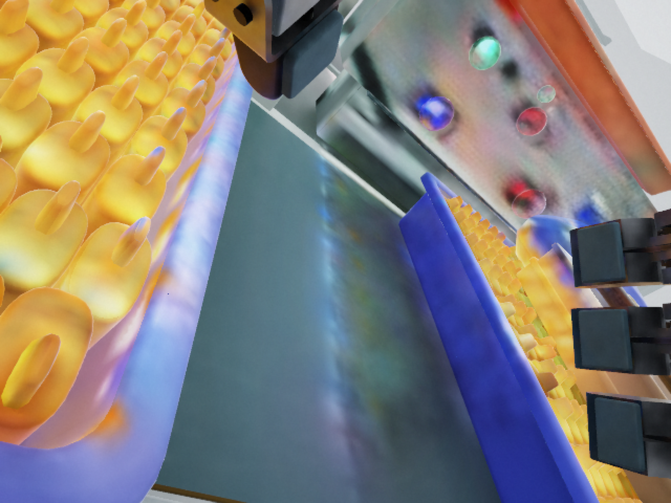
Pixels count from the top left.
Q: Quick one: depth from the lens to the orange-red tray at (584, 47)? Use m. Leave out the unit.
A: 0.48
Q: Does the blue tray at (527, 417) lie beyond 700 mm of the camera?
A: no
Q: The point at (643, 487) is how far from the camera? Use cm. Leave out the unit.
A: 36
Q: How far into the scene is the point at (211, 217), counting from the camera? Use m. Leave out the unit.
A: 0.19
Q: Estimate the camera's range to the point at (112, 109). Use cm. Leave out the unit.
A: 19
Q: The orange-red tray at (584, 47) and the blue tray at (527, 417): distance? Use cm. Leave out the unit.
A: 41
